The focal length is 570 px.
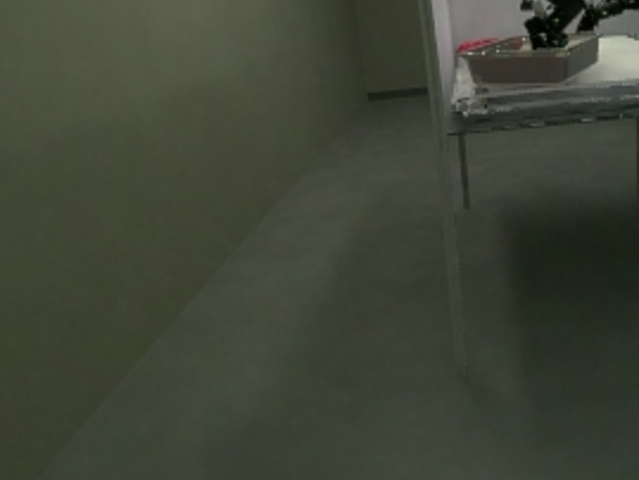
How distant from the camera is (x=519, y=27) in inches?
88.23

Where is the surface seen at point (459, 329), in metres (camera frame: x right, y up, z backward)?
(0.362, -0.241, -1.461)

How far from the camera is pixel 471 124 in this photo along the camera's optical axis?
1281 millimetres

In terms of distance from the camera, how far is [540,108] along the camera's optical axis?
48.14 inches

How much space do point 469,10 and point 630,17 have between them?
0.739m

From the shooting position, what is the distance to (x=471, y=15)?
7.463 feet

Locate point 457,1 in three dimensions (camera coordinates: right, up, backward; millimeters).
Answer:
(597, 1029, -2265)

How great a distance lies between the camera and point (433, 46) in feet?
3.879

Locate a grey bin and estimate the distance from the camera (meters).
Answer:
[542,67], 1.226 meters

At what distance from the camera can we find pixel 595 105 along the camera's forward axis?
118.6 centimetres

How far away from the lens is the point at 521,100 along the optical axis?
1273mm

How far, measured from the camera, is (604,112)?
1186 mm
